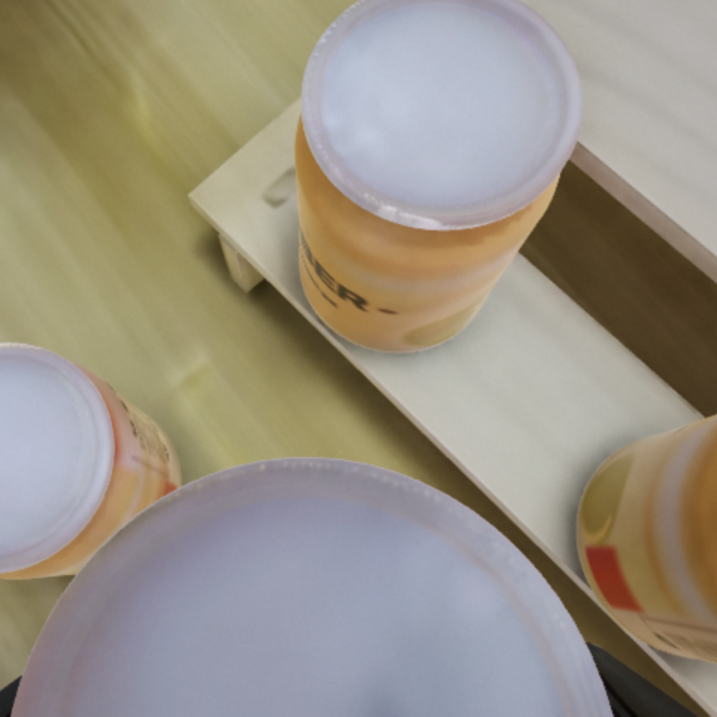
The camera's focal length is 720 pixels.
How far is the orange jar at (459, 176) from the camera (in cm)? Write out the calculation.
Actual size ≈ 5.8 cm
Edges: (296, 176), (559, 176)
Apparent size = 559 - 296 = 263 px
Depth = focal length × actual size / apparent size = 720 × 5.8 / 263 = 15.9 cm
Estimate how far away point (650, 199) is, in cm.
18.2
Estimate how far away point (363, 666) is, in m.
0.073
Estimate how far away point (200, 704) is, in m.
0.073
